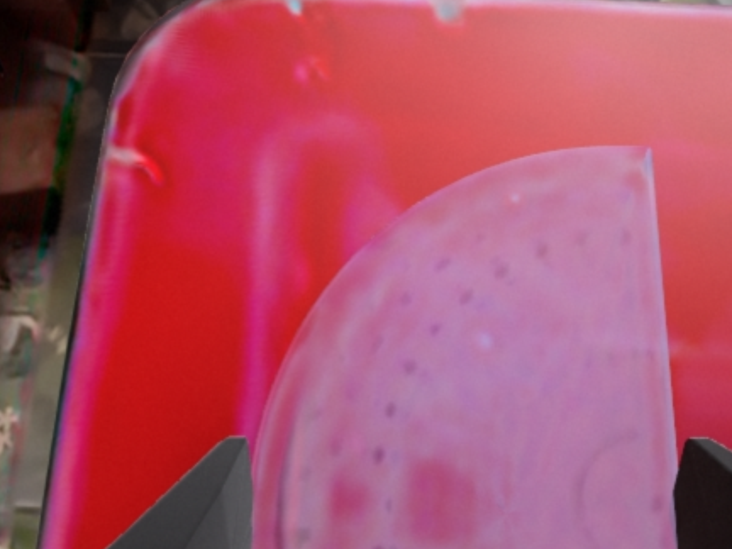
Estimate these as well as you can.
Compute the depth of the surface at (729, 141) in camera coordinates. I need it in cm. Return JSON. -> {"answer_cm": 15.0}
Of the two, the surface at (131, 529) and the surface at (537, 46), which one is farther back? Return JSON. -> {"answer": "surface at (537, 46)"}
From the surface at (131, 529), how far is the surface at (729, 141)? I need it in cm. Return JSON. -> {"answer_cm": 12.9}
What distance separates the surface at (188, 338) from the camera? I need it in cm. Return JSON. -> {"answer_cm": 14.3}
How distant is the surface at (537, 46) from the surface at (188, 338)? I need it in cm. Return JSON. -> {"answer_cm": 8.8}
